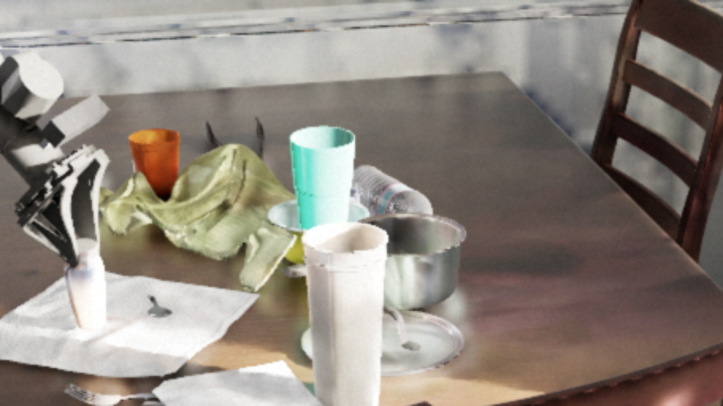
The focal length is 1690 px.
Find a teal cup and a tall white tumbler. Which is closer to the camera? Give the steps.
Teal cup: at (314, 191), depth ≈ 222.6 cm
Tall white tumbler: at (343, 305), depth ≈ 179.6 cm
Depths: 179.6 < 222.6
Closer to the camera: tall white tumbler
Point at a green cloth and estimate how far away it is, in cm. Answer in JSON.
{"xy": [216, 213], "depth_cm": 236.7}
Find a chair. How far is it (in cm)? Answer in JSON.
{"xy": [719, 40], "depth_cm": 272.1}
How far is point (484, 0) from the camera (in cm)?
309.5
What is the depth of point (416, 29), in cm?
310.0
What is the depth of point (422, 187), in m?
2.55
